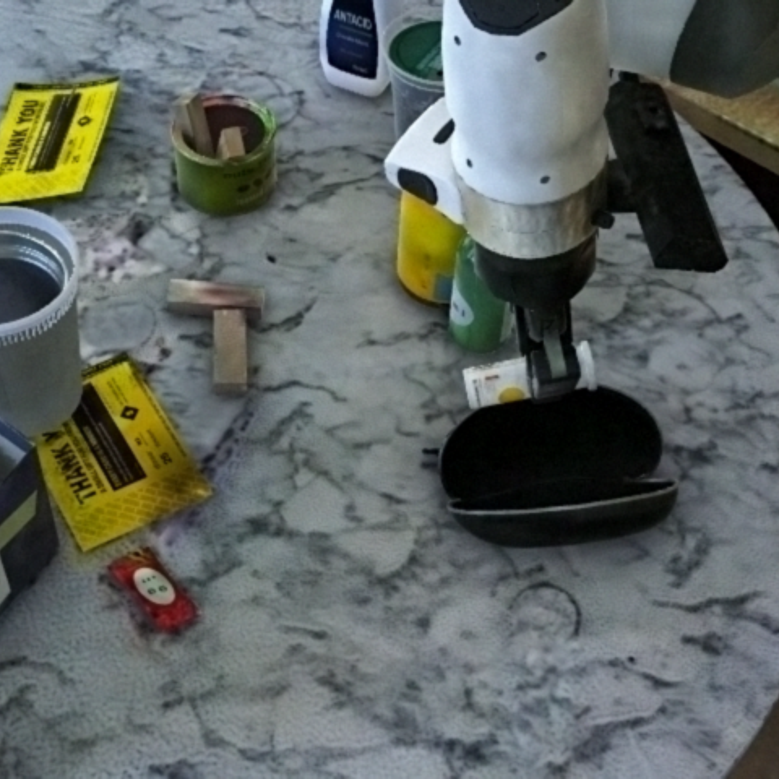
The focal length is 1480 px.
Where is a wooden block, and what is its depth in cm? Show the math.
Position in the image: (215, 296)
Edges: (167, 295), (264, 302)
Apparent size = sqrt((264 - 167)^2 + (302 - 295)^2) = 97 px
True size: about 7.7 cm
Depth = focal length * true size / apparent size = 1480 * 7.7 / 97 = 117.5 cm
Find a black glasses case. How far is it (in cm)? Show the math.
Position in the image: (515, 497)
Edges: (446, 493), (661, 450)
Apparent size = sqrt((661 - 446)^2 + (493 - 450)^2) = 219 px
True size: about 15.9 cm
Depth = focal length * true size / apparent size = 1480 * 15.9 / 219 = 107.5 cm
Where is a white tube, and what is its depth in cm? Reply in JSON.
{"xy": [497, 375], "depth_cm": 100.3}
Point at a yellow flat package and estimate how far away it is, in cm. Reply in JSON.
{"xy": [70, 135], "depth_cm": 128.3}
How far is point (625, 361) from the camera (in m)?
1.150
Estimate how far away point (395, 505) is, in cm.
106.4
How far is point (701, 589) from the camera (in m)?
1.021
